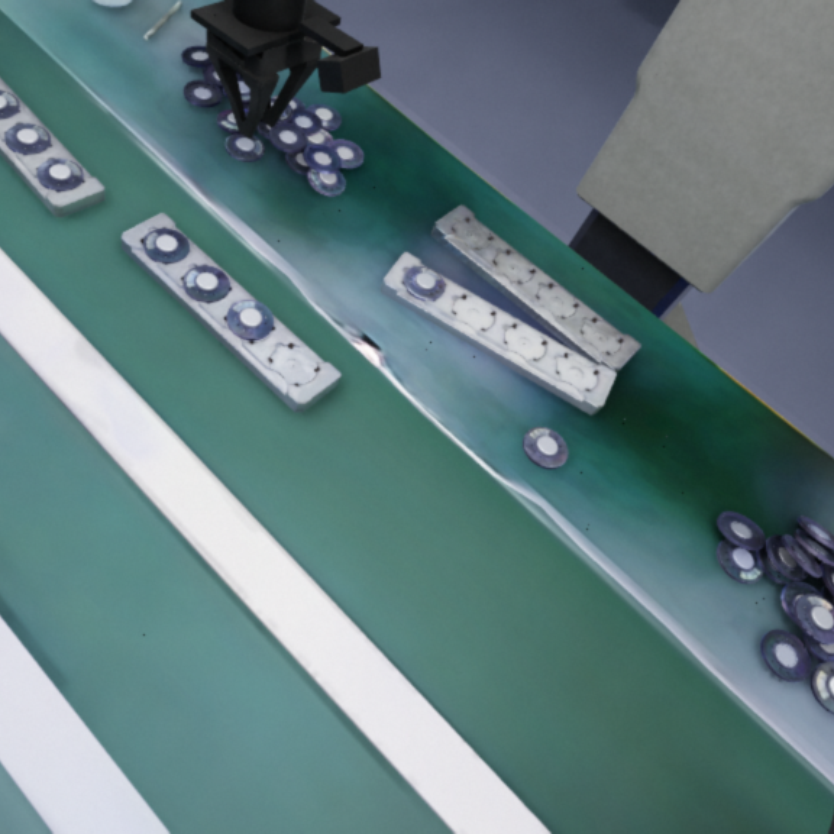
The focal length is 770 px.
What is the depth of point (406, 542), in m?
0.549
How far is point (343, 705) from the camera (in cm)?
47.7
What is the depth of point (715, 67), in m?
0.618
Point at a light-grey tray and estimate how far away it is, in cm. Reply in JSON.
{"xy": [287, 368], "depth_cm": 59.5}
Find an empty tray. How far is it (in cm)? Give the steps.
Pixel: (550, 313)
Edge pixels: (441, 217), (626, 362)
Span in pixels = √((626 − 441)² + (362 − 217)²) = 235 px
Actual span ≈ 21.2 cm
Depth = focal length × actual span ÷ span in pixels = 770 × 21.2 ÷ 235 = 69.5 cm
